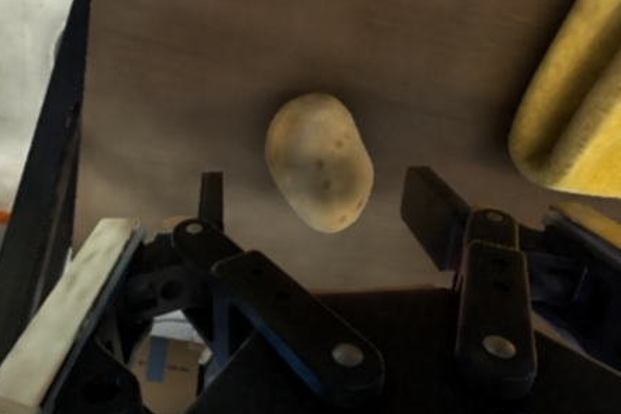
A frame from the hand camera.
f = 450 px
Q: tool tip to the surface at (65, 210), distance please
A: Estimated at 13.7 cm.
Q: Forward gap along the gripper's axis between gripper tips and the surface at (199, 155)?
A: Still 3.5 cm.
Q: Is the surface at (199, 155) to the gripper's left or to its right?
A: Should be left.
